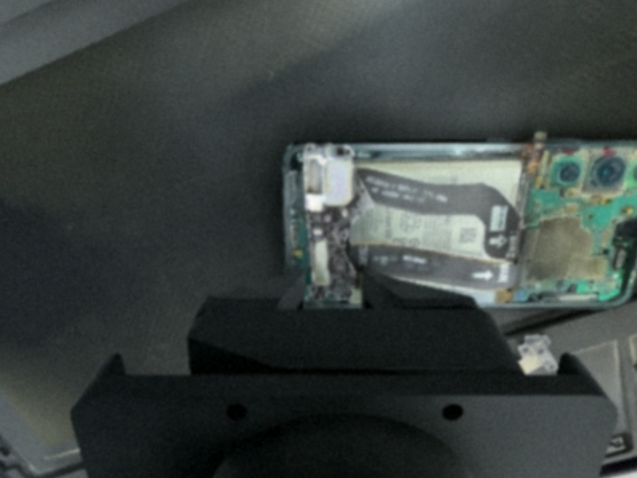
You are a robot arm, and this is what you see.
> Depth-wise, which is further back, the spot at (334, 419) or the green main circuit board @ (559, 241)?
The farther one is the green main circuit board @ (559, 241).
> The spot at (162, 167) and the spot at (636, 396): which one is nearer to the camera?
the spot at (162, 167)
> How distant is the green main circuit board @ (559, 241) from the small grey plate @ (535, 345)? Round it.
Around 5 centimeters.
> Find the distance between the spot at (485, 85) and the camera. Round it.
17 centimeters, roughly.
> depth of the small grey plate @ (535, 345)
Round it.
Close to 21 centimeters.
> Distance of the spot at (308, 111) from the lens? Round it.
18 centimeters from the camera.
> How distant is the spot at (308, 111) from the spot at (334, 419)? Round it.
Just about 12 centimeters.
